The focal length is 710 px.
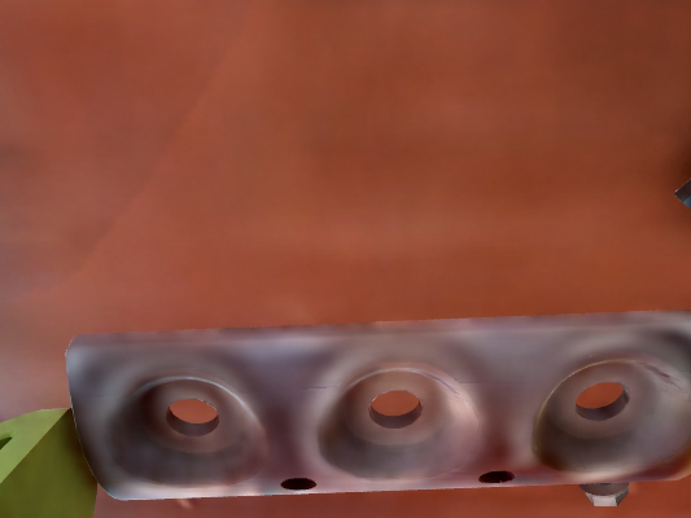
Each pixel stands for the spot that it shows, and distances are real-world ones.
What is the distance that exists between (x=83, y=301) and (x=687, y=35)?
0.414 feet

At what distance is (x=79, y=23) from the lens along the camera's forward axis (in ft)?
0.39

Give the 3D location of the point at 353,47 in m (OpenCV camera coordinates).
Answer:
(0.001, -0.036, 0.121)

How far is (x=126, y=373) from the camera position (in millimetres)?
84

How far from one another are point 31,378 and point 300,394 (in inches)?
4.04

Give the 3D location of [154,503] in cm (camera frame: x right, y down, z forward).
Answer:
(-5.1, 6.5, 18.8)

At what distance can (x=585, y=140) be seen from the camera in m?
0.13

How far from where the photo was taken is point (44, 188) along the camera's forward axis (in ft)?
0.44

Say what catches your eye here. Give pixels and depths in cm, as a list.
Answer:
- metal plate (278, 374): 8.4 cm

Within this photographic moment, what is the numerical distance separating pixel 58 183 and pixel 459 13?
8.0 centimetres

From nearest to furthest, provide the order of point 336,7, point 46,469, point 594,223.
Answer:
1. point 46,469
2. point 336,7
3. point 594,223

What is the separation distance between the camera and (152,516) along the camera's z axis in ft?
0.63

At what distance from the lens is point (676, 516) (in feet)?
0.64

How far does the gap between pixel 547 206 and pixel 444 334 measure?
2.58 inches

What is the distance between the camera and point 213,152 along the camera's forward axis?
0.430 feet

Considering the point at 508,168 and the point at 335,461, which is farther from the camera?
the point at 508,168

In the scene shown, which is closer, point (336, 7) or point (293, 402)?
point (293, 402)

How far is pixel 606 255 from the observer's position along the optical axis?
146 millimetres
